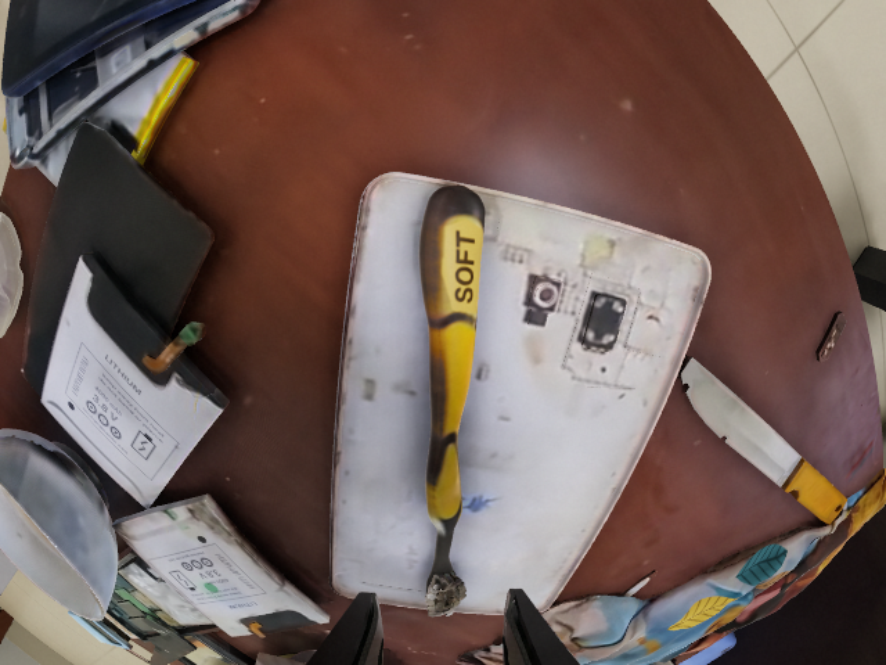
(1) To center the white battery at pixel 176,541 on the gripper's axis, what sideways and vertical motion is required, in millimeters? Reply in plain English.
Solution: The in-plane displacement from the gripper axis to the white battery at pixel 176,541 amounts to 119 mm to the left and 34 mm down.
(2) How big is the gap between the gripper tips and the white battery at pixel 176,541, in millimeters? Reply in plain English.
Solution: Measured at the fingertips, my distance to the white battery at pixel 176,541 is 132 mm.
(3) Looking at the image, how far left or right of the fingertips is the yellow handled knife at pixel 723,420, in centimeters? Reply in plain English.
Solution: The lateral shift required before the jaws line up with the yellow handled knife at pixel 723,420 is 10.6 cm to the right.
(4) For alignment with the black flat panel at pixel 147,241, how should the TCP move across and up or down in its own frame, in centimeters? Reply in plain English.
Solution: To line the gripper up with the black flat panel at pixel 147,241 in its own frame, it should move 9.1 cm to the left and 9.2 cm up.
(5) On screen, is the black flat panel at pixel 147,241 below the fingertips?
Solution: No.
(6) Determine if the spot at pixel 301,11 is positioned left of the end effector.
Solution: Yes.
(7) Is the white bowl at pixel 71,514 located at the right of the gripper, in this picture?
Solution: No.
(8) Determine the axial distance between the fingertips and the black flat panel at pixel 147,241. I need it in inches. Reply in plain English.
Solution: Projected onto the approach axis, the distance from the fingertips to the black flat panel at pixel 147,241 comes to 1.6 in.
